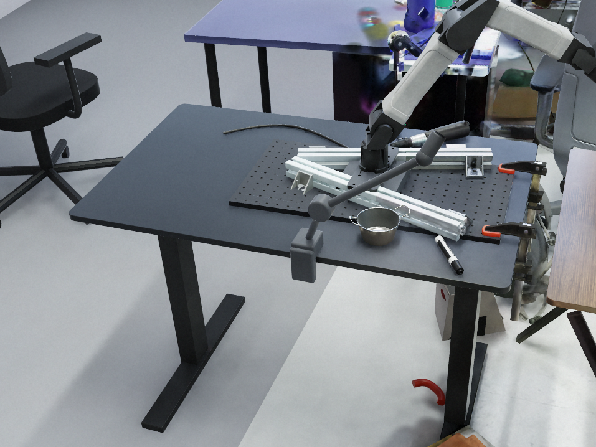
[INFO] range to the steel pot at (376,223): 1.69 metres
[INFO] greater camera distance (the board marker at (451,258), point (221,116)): point (221,116)
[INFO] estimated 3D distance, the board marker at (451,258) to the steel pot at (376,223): 0.20 metres
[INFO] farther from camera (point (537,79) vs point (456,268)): point (537,79)
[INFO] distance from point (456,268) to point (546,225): 1.27 metres
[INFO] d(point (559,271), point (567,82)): 1.04 metres
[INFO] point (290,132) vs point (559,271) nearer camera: point (559,271)
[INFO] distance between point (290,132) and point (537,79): 0.91 metres
